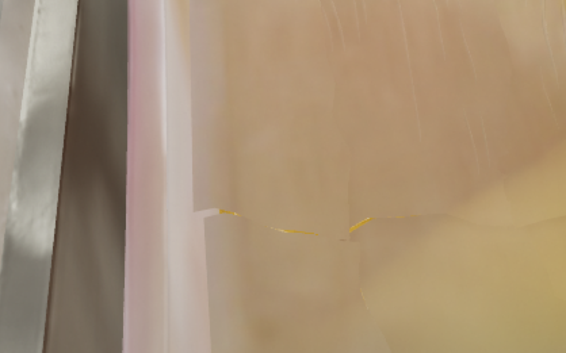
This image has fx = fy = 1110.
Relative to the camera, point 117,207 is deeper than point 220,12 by 12.9 centimetres.
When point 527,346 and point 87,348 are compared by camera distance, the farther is point 87,348.
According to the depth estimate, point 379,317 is 50.3 centimetres from the camera.
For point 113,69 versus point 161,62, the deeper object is point 113,69.
